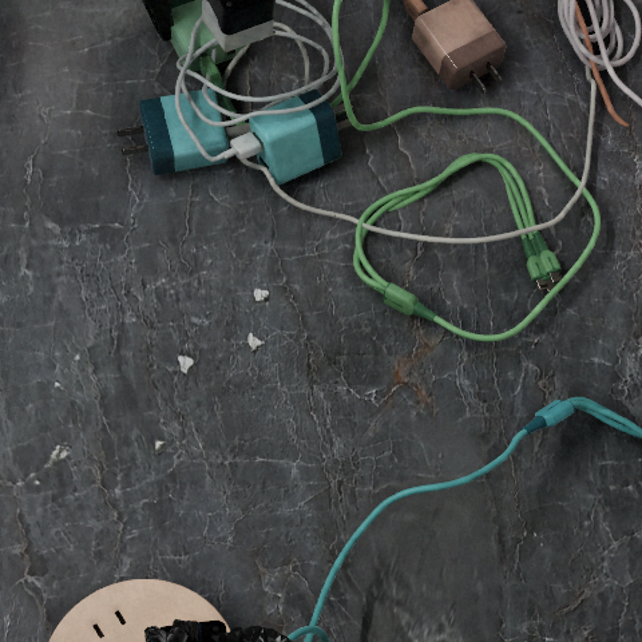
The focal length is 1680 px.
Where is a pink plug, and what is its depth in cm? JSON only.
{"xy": [442, 40], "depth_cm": 102.8}
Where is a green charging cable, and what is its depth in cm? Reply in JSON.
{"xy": [507, 113], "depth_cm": 104.1}
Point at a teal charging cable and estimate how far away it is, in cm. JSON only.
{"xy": [557, 412], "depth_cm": 93.5}
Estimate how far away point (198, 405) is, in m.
0.94
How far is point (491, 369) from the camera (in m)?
0.98
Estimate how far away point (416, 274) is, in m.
0.99
